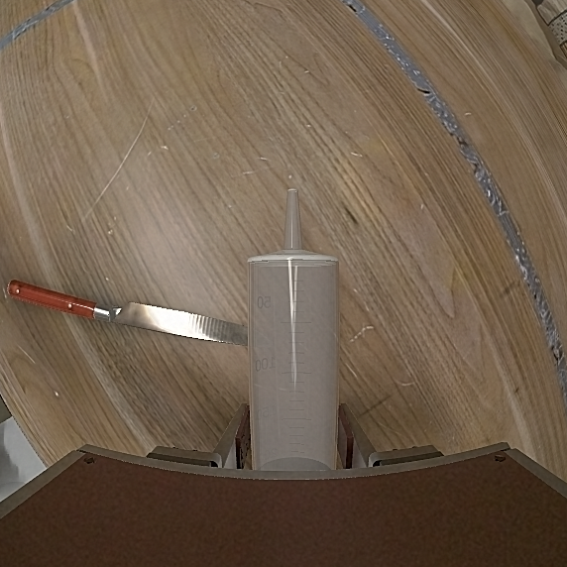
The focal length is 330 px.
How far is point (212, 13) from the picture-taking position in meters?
0.216

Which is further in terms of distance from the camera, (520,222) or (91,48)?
(520,222)

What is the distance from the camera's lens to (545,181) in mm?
256

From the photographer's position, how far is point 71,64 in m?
0.202

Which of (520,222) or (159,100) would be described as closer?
(159,100)

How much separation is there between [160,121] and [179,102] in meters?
0.022

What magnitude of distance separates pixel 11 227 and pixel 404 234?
32.0cm

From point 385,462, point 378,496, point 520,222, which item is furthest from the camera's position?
point 520,222

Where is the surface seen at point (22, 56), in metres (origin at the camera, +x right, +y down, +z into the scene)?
(-0.269, -0.218, 0.194)

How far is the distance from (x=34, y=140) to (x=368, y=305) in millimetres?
307

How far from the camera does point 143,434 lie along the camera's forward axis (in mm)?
214

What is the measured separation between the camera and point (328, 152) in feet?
0.749

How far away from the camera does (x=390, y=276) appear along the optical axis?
234mm

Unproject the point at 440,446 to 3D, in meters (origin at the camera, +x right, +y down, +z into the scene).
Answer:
(0.136, 0.148, 0.241)

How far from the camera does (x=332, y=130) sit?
0.229 meters

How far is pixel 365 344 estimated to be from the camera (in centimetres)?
23.2

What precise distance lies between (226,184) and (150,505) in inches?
7.85
